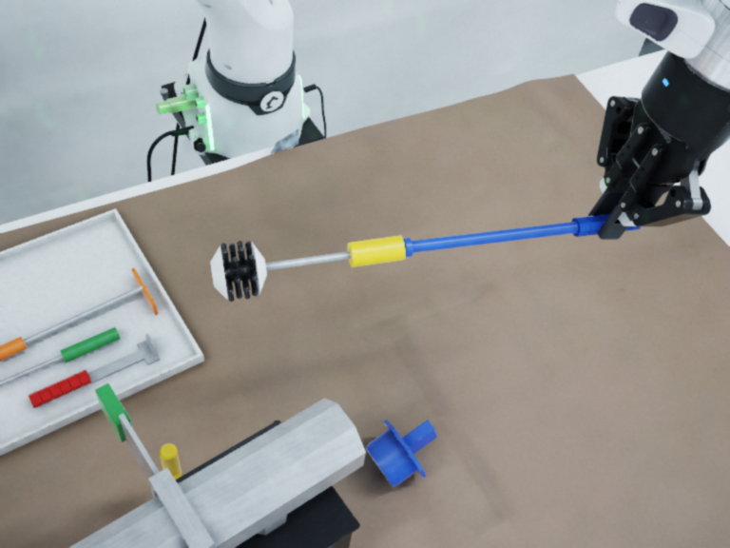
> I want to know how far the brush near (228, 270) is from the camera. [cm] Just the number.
66.2
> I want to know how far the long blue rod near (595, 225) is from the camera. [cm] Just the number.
74.4
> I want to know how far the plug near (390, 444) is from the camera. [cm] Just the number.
82.9
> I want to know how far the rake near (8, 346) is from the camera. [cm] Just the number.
89.3
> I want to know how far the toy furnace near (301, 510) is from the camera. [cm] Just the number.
71.2
